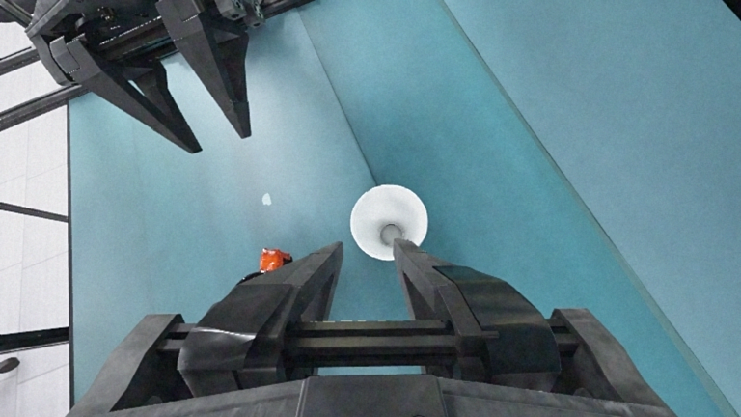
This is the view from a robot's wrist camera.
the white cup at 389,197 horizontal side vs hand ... Right
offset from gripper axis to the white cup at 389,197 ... 0.026 m right / 0.031 m down
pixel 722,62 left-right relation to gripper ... Right
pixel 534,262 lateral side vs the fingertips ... Right
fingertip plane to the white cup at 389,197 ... 0.142 m
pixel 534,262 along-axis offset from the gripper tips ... 0.117 m
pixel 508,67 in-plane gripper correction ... 0.201 m right / 0.107 m up
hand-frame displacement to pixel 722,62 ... 0.256 m right / 0.104 m up / 0.074 m forward
